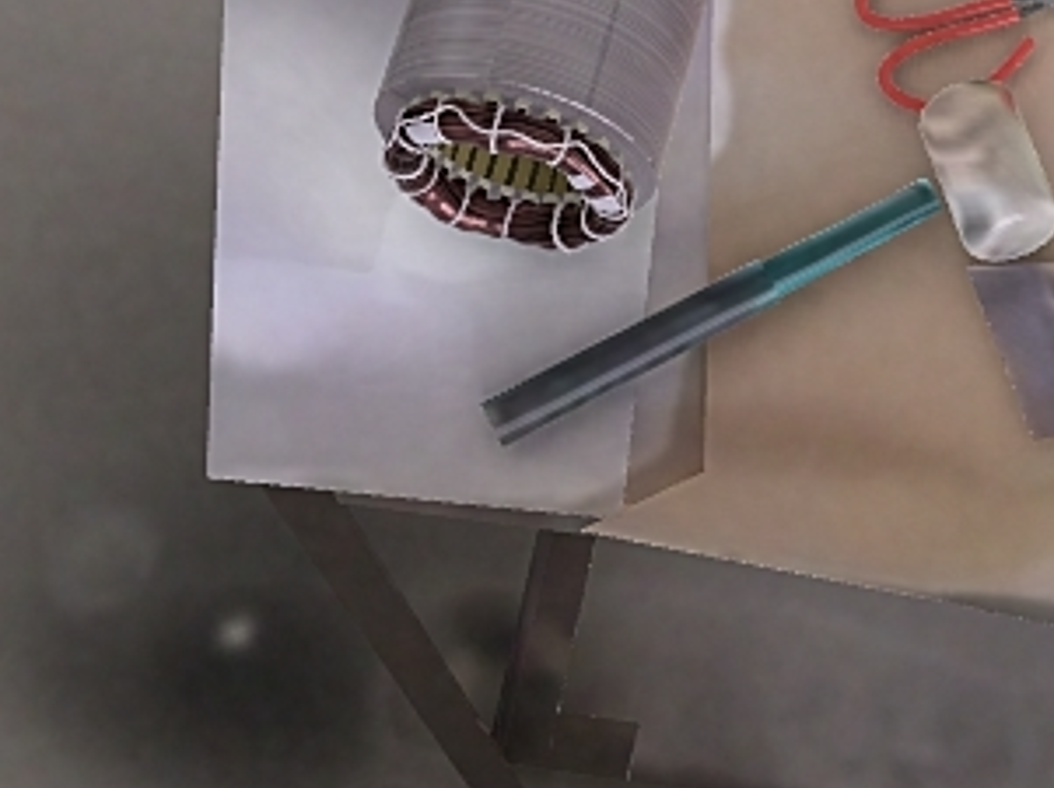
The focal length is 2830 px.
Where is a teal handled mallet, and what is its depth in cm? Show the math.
Pixel: (516, 408)
Edge pixels: (490, 426), (934, 191)
Apparent size = √((934 − 490)² + (426 − 191)²) = 502 px
Physical size ≈ 24.8 cm
Distance = focal length × physical size ÷ apparent size = 2830 × 24.8 ÷ 502 = 139.8 cm
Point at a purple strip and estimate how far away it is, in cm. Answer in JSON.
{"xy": [1052, 348], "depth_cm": 138.4}
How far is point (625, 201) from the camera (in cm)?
137.2
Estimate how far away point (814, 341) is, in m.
1.409
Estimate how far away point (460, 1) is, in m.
1.369
